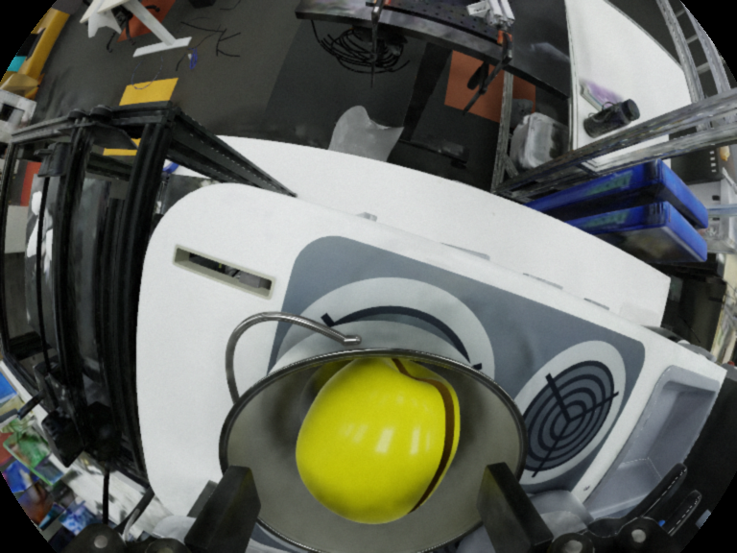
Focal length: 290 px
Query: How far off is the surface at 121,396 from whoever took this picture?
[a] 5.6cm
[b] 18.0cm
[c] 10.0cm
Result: b
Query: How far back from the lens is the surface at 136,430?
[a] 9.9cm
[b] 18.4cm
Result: b
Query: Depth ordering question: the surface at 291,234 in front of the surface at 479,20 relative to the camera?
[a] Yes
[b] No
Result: a
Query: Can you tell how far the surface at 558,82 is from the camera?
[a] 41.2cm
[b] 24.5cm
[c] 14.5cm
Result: a
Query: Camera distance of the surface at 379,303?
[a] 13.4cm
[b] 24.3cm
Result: a
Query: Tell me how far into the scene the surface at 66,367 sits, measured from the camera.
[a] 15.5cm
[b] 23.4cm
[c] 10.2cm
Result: a
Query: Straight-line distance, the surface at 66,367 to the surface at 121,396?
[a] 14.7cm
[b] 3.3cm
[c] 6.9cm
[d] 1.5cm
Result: c
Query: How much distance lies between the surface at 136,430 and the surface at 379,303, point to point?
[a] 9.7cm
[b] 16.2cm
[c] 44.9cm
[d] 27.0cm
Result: d
